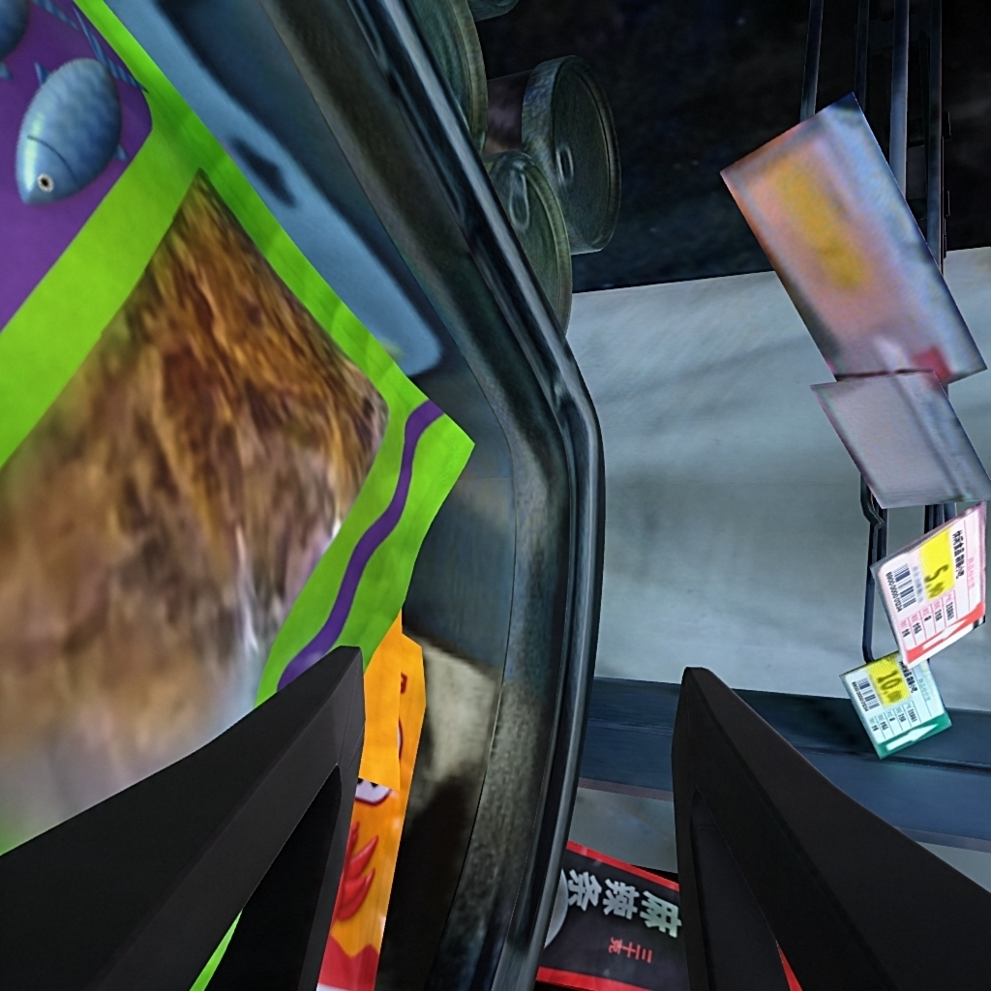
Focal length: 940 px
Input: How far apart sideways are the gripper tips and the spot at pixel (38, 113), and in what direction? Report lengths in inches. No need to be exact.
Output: 4 in left or so.
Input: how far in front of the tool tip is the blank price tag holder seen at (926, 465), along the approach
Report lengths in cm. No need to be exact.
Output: Approx. 20 cm.
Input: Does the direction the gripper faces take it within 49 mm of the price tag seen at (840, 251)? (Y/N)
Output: N
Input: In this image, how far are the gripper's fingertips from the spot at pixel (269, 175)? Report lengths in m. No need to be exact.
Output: Estimated at 0.20 m.
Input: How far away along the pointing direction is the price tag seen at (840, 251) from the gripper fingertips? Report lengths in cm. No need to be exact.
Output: About 16 cm along the axis.
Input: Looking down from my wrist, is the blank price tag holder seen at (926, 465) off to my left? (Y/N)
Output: N
